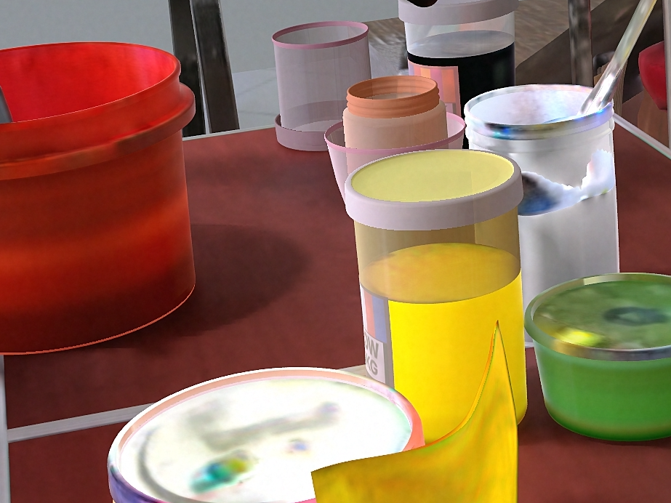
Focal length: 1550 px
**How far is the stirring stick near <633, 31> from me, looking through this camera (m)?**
around 0.990 meters

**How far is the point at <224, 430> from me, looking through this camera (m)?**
around 0.677 meters

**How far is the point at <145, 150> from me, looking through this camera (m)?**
around 1.082 meters

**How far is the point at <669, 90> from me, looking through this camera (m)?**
around 2.701 meters

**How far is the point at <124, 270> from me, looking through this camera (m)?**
around 1.091 meters

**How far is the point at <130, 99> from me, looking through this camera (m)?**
around 1.056 meters

